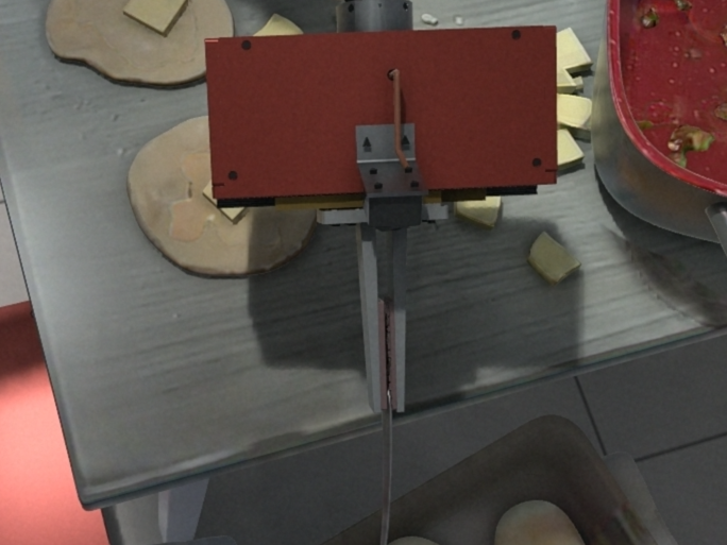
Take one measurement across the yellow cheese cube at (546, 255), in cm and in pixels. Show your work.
Actual size ≈ 2.8 cm
Endpoints: (533, 242), (567, 276)
Apparent size = √((567 − 533)² + (276 − 242)²) = 48 px
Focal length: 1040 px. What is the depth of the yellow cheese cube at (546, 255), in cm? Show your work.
Depth = focal length × actual size / apparent size = 1040 × 2.8 / 48 = 60.7 cm
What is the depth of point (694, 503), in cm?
158.4
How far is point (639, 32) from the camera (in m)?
0.671
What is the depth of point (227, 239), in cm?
59.7
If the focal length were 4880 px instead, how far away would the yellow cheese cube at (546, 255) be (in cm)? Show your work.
Depth = focal length × actual size / apparent size = 4880 × 2.8 / 48 = 284.7 cm
